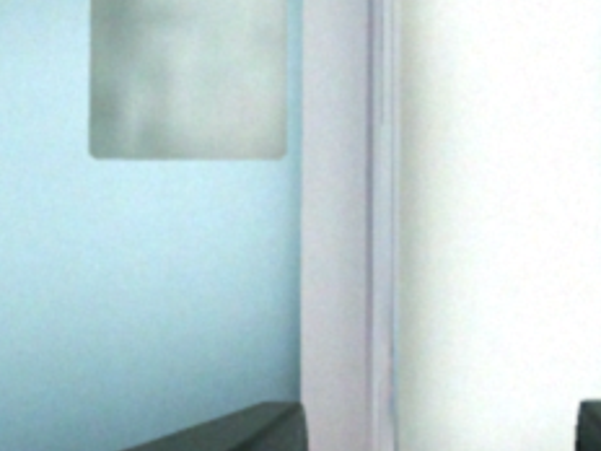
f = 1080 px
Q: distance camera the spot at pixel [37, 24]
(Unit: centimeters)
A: 10.4 cm
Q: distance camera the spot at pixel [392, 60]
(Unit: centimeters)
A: 9.1 cm
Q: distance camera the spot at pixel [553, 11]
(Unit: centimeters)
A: 9.7 cm
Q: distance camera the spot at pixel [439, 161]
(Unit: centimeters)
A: 9.9 cm
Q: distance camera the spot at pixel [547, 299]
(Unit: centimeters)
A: 9.6 cm
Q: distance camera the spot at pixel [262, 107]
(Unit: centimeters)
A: 10.0 cm
